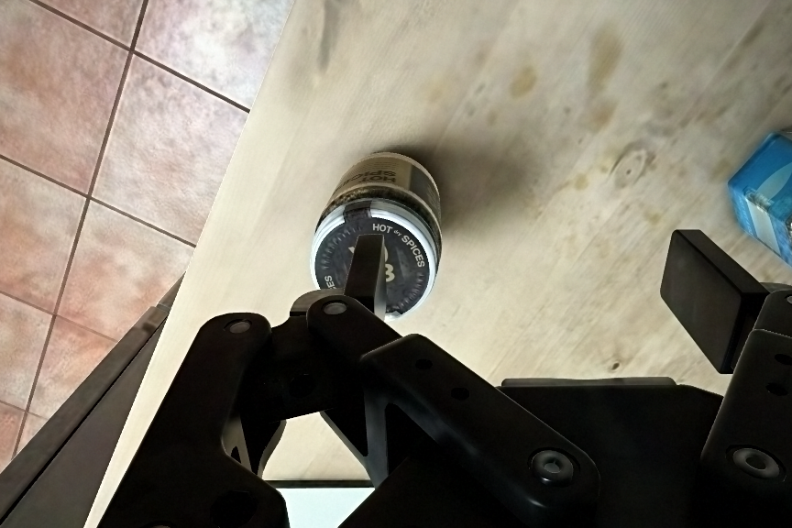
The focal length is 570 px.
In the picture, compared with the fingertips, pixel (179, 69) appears higher.
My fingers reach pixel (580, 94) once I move 2.0 inches right, 0.8 inches up and 5.3 inches forward.
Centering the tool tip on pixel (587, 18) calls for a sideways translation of 1.9 inches right.
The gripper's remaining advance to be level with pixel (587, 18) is 5.3 inches.
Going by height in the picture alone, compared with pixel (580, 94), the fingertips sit lower.
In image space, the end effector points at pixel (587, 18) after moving up.
